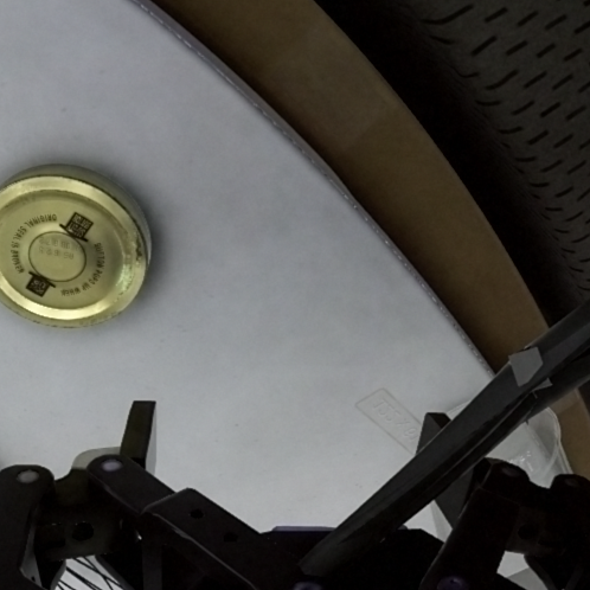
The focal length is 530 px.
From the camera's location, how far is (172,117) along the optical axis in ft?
0.53

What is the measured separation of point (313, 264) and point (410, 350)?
0.07 m

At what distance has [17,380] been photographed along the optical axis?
8.58 inches

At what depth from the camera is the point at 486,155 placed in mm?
324

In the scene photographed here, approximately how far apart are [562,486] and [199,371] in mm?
157

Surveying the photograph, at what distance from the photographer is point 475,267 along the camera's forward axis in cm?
26.2

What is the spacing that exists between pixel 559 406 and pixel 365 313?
21.4 centimetres

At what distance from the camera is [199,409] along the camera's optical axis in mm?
243

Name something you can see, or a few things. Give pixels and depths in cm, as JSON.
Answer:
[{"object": "gold lid", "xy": [75, 250], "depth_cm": 17.2}]

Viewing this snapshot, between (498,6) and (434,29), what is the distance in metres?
0.03

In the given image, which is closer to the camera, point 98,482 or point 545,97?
point 98,482

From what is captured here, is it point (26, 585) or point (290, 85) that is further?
point (290, 85)

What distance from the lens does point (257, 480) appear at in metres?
0.28

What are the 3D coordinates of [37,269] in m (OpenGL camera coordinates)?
(-0.092, 0.012, -0.174)

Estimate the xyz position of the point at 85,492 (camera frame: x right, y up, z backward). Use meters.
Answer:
(-0.046, -0.043, -0.103)

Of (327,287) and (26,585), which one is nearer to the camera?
(26,585)

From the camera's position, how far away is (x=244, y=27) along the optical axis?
18.3 cm

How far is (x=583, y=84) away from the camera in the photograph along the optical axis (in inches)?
8.66
